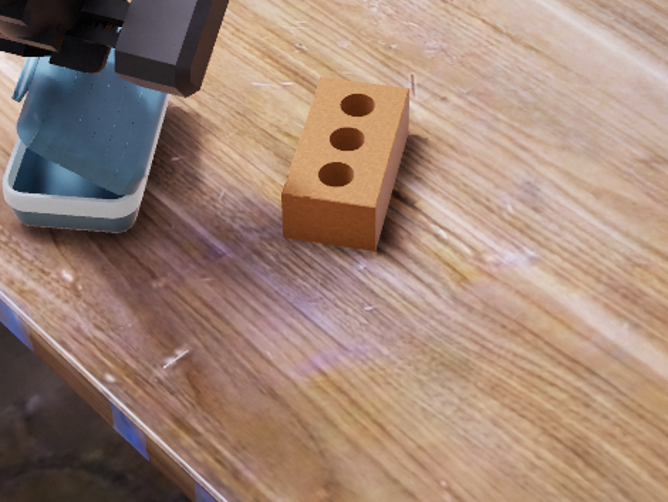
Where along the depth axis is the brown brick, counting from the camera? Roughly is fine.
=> 106cm
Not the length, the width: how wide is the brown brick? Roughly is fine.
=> 6cm
